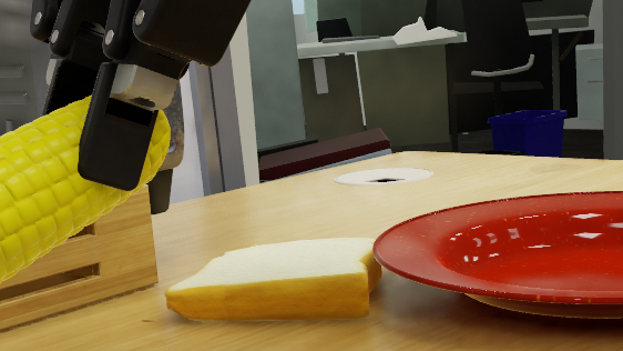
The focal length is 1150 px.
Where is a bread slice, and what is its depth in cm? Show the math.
Position in the image: (287, 291)
Edge pixels: (181, 281), (379, 278)
Span in pixels = √((379 - 181)² + (281 - 278)²) = 198 px
Physical span ≈ 11.4 cm
Depth = focal length × physical span / span in pixels = 1150 × 11.4 / 198 = 66.2 cm
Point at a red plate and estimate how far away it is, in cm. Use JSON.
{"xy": [575, 273], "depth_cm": 64.9}
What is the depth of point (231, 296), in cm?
61.4
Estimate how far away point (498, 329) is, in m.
0.566
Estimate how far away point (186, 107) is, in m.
1.086
